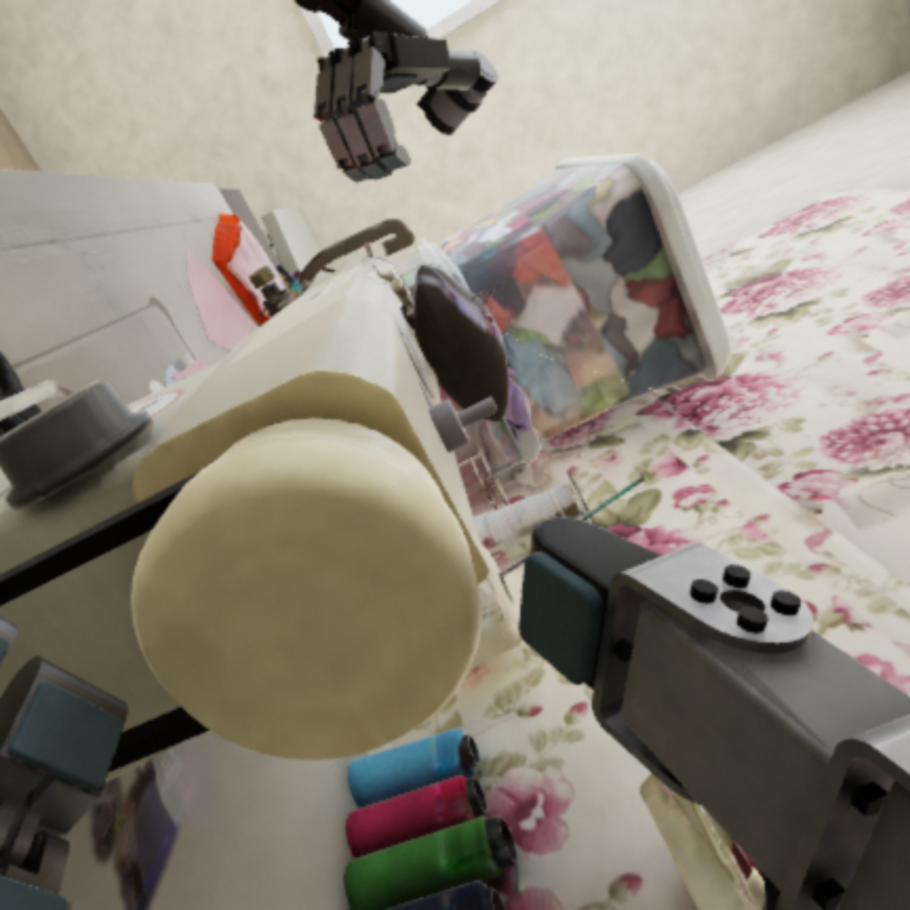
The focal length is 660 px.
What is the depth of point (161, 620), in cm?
14.1
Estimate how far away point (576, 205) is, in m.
0.827
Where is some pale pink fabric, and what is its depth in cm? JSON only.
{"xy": [215, 317], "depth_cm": 77.5}
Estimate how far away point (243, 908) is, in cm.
36.3
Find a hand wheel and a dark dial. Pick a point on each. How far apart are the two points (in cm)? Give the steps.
Hand wheel: at (335, 538), depth: about 13.2 cm
Dark dial: at (49, 447), depth: about 18.7 cm
Offset in the image plane: about 8.6 cm
Depth offset = 18.7 - 13.2 = 5.5 cm
Total distance = sqrt(offset in the image plane^2 + depth offset^2) = sqrt(8.6^2 + 5.5^2) = 10.2 cm
